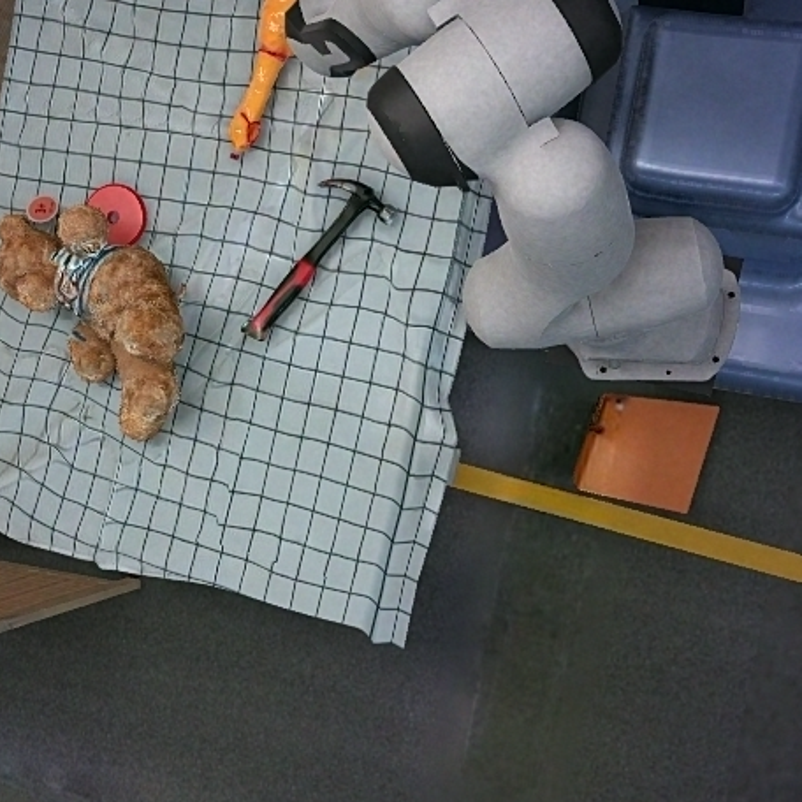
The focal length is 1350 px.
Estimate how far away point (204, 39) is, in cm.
186.6
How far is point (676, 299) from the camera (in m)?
1.31
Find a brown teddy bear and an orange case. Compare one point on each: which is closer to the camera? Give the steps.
Brown teddy bear: pixel (81, 275), depth ≈ 181.7 cm
Orange case: pixel (637, 438), depth ≈ 237.7 cm
Depths: 181.7 < 237.7
Closer to the camera: brown teddy bear
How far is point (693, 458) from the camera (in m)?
2.35
